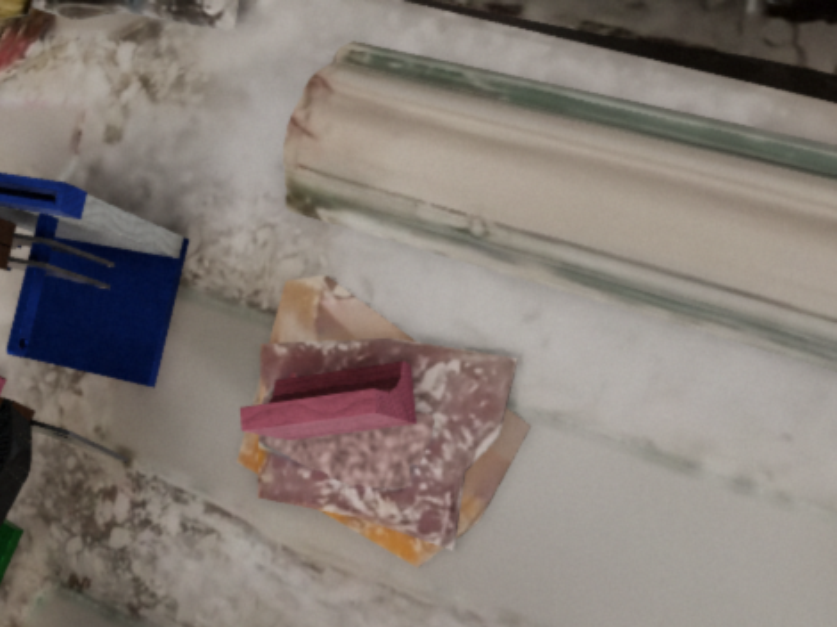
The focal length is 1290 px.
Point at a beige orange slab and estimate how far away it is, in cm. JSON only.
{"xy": [328, 303], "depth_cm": 87.4}
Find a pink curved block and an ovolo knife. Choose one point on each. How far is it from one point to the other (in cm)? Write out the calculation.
Pink curved block: at (303, 417), depth ≈ 78.5 cm
Ovolo knife: at (11, 239), depth ≈ 83.4 cm
Gap in the image plane ≈ 21.8 cm
Depth gap = 83.4 − 78.5 = 4.9 cm
Straight-line distance = √(gap in the image plane² + depth gap²) = √(21.8² + 4.9²) = 22.3 cm
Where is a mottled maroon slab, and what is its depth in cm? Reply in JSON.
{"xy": [390, 485], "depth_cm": 83.0}
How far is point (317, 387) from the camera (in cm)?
83.9
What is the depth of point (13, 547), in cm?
95.3
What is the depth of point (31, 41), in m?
1.023
